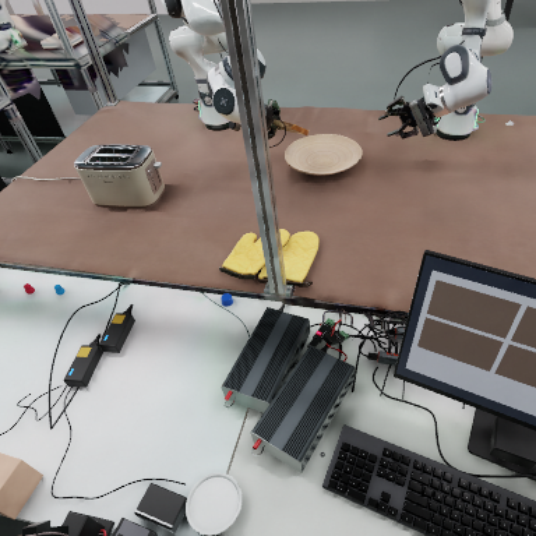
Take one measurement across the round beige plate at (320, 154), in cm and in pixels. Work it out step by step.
True size: about 30.2 cm
Edges: (284, 154), (362, 154)
Size in the image = 362 - 284 = 78 px
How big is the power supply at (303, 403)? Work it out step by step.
True size: about 24.6 cm
Edges: (274, 456), (330, 355)
Size in the image = sqrt((330 - 274)^2 + (456 - 355)^2) = 115 px
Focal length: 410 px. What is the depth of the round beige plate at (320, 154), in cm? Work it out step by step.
Depth = focal length * true size / size in the image = 410 * 30.2 / 78 = 158.7 cm
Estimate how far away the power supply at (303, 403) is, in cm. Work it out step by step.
Depth = focal length * true size / size in the image = 410 * 24.6 / 115 = 87.7 cm
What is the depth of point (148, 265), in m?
1.28
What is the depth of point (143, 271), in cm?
126.7
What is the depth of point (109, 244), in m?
1.37
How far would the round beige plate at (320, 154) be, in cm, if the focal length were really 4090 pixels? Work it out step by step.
Depth = focal length * true size / size in the image = 4090 * 30.2 / 78 = 1583.6 cm
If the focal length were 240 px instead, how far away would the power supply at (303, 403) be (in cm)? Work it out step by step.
Depth = focal length * true size / size in the image = 240 * 24.6 / 115 = 51.3 cm
